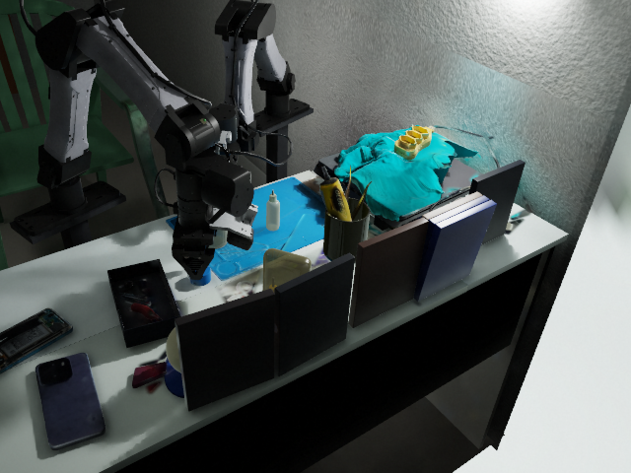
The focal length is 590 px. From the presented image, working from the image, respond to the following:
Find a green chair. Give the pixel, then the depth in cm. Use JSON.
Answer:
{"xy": [15, 166], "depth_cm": 199.3}

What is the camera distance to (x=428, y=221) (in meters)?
0.939

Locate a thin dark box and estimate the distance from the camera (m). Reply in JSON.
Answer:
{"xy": [315, 331], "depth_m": 0.887}

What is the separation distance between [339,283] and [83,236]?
63.0 cm

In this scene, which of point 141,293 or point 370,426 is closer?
point 141,293

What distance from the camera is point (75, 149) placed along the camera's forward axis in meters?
1.066

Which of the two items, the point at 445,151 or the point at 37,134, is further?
the point at 37,134

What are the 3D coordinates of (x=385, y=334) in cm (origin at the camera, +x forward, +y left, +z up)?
(104.2, -12.5, -17.3)

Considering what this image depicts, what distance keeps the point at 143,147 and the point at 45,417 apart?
1.396 meters

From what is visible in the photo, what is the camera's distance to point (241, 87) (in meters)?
1.227

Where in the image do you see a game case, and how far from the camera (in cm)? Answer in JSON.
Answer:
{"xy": [236, 361], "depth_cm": 81.9}

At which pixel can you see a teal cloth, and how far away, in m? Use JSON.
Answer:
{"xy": [377, 164], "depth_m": 1.192}

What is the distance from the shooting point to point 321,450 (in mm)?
1129

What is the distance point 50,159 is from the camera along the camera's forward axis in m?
1.070

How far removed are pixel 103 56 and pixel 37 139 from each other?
1464 mm

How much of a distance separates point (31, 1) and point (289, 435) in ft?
6.125

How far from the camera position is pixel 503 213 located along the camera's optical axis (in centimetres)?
116.2

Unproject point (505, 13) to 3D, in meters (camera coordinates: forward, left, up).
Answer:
(1.181, -0.380, 0.447)

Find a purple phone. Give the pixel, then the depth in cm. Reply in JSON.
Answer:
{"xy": [68, 397], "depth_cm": 82.8}

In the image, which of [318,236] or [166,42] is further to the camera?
[166,42]

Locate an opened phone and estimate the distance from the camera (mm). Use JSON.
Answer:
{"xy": [47, 326], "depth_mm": 940}

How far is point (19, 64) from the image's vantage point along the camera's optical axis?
2152 millimetres

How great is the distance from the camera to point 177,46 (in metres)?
2.616
